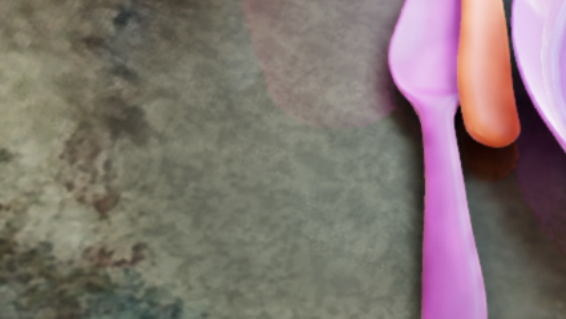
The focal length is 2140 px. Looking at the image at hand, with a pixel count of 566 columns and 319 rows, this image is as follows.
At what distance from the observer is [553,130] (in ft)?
2.047

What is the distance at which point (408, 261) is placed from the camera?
2.046 feet

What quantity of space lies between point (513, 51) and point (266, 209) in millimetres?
101

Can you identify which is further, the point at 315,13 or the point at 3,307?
the point at 315,13

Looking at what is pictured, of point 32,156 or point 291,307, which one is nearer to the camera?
point 291,307

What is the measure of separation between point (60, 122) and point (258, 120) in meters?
0.062

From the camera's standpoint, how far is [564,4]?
2.256ft

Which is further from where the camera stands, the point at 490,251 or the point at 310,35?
the point at 310,35

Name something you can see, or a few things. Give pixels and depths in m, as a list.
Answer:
- purple spoon [445,317]: 0.602 m

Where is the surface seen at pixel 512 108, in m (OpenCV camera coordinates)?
(0.070, -0.016, 0.651)

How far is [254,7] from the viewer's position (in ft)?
2.293

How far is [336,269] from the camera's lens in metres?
0.623

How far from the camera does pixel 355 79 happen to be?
0.675 meters

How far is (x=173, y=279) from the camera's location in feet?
2.044

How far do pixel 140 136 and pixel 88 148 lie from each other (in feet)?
0.054

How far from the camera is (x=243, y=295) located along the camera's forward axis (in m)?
0.618

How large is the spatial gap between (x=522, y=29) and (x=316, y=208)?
86 millimetres

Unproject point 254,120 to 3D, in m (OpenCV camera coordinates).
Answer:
(-0.009, -0.012, 0.665)
